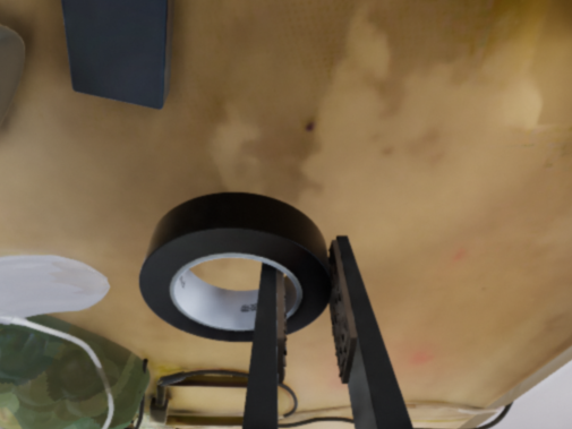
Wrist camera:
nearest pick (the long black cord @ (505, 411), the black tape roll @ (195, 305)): the black tape roll
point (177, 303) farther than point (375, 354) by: 3.6 cm
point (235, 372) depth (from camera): 31.0 cm
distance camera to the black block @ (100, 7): 11.4 cm
